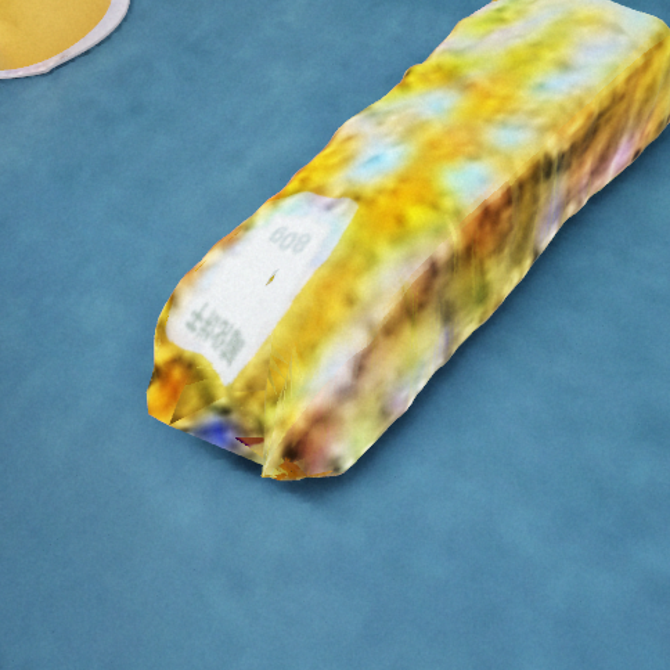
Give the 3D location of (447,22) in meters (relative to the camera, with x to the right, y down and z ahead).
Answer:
(0.045, -0.123, 0.235)

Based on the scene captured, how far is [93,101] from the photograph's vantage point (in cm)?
25.3

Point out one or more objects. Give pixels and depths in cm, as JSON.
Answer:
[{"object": "yellow snack package", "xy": [341, 287], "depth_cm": 13.3}]

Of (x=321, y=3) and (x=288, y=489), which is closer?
(x=288, y=489)

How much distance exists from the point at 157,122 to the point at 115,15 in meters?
0.082

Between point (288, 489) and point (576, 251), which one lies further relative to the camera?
point (576, 251)

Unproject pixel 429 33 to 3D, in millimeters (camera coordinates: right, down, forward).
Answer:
(38, -118, 234)

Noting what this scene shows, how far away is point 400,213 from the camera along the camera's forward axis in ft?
0.440

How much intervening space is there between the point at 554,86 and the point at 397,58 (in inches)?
3.88

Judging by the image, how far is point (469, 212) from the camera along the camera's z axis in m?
0.134

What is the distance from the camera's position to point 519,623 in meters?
0.119

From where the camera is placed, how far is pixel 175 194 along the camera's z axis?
0.213m

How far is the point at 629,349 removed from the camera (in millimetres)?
148

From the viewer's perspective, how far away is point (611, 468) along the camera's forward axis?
0.133 metres

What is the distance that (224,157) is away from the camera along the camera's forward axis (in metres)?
0.218

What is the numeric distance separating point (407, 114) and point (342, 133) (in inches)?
0.68

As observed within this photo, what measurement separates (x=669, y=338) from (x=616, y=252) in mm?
30

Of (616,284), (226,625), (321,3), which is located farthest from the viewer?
(321,3)
